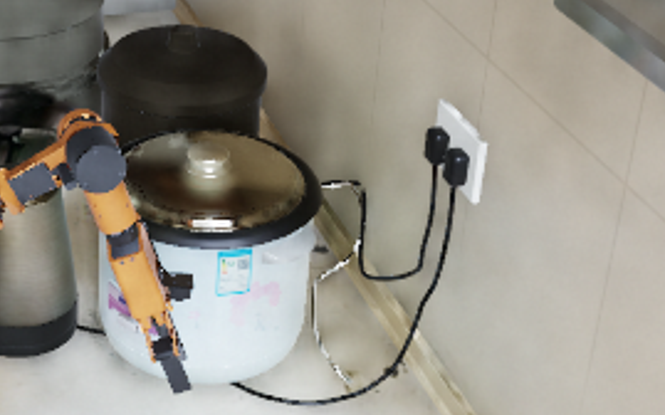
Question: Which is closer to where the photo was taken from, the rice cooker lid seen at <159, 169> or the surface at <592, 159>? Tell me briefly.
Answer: That's the surface at <592, 159>.

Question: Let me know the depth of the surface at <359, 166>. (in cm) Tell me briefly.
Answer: Maybe 208 centimetres.

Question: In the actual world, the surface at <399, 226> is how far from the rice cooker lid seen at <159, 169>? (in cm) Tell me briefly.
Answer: Approximately 36 centimetres.

